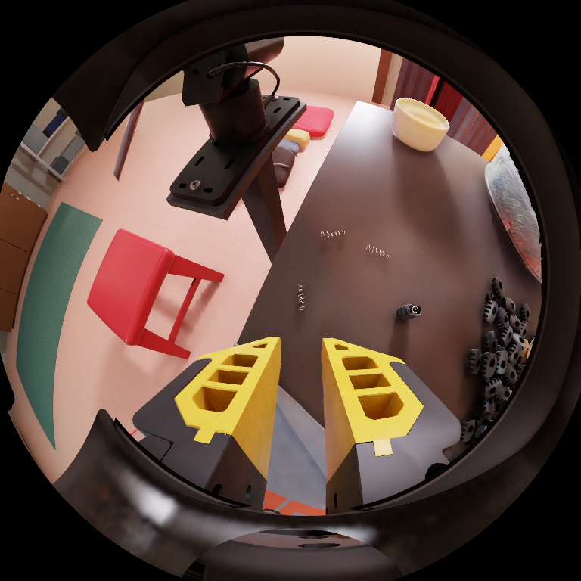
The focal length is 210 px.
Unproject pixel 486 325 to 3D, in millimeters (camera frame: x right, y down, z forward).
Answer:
(179, 32, 134)

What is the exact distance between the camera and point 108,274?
0.406 metres

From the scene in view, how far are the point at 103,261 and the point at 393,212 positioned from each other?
65.7 cm

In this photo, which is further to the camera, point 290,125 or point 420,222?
point 290,125

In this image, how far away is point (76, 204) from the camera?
0.892 metres

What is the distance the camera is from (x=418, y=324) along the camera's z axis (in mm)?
142

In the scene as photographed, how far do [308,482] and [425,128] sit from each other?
0.341m

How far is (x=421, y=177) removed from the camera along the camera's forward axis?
6.81 inches

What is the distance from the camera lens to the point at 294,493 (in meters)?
0.114

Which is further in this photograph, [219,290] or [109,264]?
[219,290]

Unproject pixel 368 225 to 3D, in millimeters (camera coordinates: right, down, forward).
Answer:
(65, -54, 163)

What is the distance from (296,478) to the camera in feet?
0.383

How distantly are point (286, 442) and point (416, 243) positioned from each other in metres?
0.187

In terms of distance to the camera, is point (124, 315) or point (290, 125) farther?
point (124, 315)

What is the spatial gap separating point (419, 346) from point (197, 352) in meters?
0.623

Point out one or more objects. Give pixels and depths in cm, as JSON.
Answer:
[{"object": "red stool", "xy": [121, 276], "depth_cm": 40.0}]

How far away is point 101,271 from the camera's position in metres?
0.411

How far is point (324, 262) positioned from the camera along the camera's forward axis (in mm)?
158
